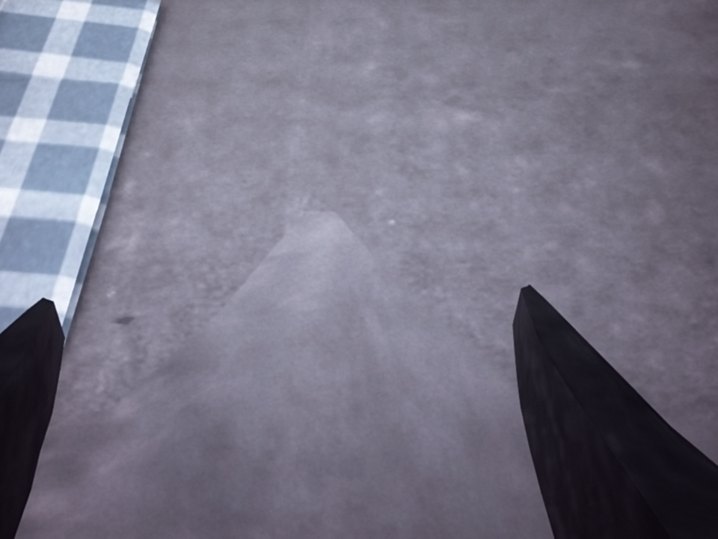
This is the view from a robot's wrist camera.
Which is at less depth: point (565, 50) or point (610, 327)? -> Point (610, 327)
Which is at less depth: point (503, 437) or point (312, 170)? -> Point (503, 437)
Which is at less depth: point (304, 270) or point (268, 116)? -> Point (304, 270)
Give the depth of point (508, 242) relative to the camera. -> Approx. 31.1 cm
